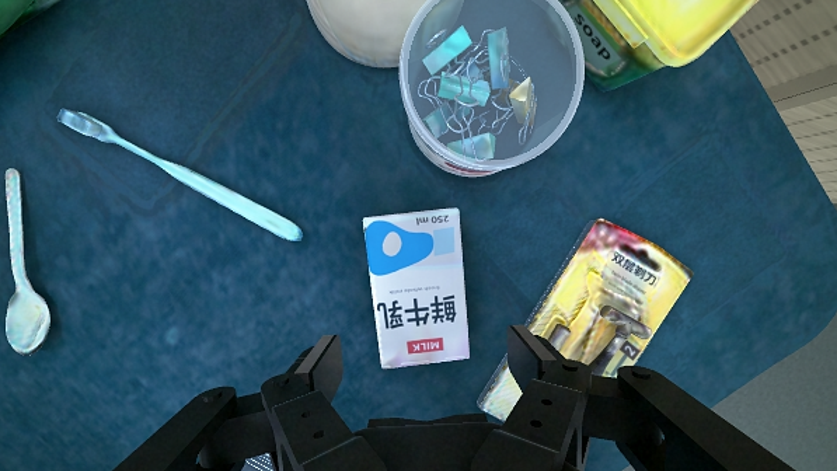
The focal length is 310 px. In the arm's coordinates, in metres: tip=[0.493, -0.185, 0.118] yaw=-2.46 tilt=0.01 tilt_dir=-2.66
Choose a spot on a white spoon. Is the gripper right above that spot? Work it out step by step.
White spoon: pixel (28, 339)
Going straight down, the gripper lands at: (421, 305)
Gap right in the picture: about -0.313 m
Gap up in the picture: about -0.021 m
Picture right, in the arm's axes = (cos(yaw), sin(yaw)) = (cos(-2.46), sin(-2.46)) = (-0.777, -0.630)
Picture up, in the arm's axes = (-sin(yaw), cos(yaw)) = (0.630, -0.777)
Move = gap right * picture right + gap up * picture up = -0.313 * (-0.777, -0.630) + (-0.021) * (0.630, -0.777) = (0.230, 0.214) m
Goal = tip + move = (0.493, -0.185) + (0.230, 0.214) = (0.723, 0.029) m
Length of the move = sqrt(0.230^2 + 0.214^2) = 0.314 m
Lined up (within 0.02 m)? 0.314 >= 0.02, so no
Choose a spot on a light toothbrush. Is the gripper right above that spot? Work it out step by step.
Light toothbrush: pixel (182, 174)
Going straight down, the gripper lands at: (421, 305)
Gap right in the picture: about -0.173 m
Gap up in the picture: about 0.100 m
Picture right, in the arm's axes = (cos(yaw), sin(yaw)) = (cos(-2.46), sin(-2.46)) = (-0.777, -0.630)
Picture up, in the arm's axes = (-sin(yaw), cos(yaw)) = (0.630, -0.777)
Move = gap right * picture right + gap up * picture up = -0.173 * (-0.777, -0.630) + 0.100 * (0.630, -0.777) = (0.197, 0.031) m
Goal = tip + move = (0.493, -0.185) + (0.197, 0.031) = (0.690, -0.154) m
Length of the move = sqrt(0.197^2 + 0.031^2) = 0.199 m
Lined up (within 0.02 m)? 0.199 >= 0.02, so no
